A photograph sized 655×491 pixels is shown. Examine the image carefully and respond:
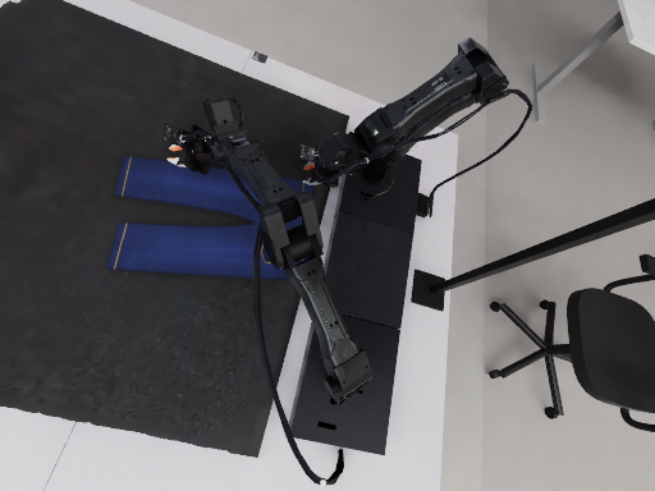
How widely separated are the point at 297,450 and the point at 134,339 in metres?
0.405

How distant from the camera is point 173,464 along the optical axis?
0.604 meters

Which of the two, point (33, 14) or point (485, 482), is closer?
point (33, 14)

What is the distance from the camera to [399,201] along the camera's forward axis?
0.902m

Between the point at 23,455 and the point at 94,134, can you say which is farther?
the point at 94,134

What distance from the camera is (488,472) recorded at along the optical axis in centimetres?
145.6

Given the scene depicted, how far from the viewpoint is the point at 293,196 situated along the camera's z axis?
521 millimetres

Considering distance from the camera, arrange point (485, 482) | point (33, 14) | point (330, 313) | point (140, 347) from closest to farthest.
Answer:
point (330, 313) → point (140, 347) → point (33, 14) → point (485, 482)

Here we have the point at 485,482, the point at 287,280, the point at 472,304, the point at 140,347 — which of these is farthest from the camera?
the point at 472,304

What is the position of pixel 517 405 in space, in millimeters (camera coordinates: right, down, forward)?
(997, 843, 1611)

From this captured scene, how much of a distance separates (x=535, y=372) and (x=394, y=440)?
4.667ft

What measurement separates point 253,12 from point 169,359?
2.361 m

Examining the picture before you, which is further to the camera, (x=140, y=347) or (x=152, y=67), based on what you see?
(x=152, y=67)

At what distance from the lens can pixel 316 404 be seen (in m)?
0.657

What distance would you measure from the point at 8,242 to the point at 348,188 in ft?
2.572

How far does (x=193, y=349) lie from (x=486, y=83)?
813 mm

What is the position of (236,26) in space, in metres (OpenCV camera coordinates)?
(-0.603, -1.446, 2.023)

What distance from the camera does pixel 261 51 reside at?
78.86 inches

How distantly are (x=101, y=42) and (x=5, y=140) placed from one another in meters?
0.382

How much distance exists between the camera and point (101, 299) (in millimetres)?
658

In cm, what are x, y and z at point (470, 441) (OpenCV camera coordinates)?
(68.9, 94.9, 148.3)

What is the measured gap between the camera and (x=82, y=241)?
0.688m

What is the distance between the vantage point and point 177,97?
877 mm
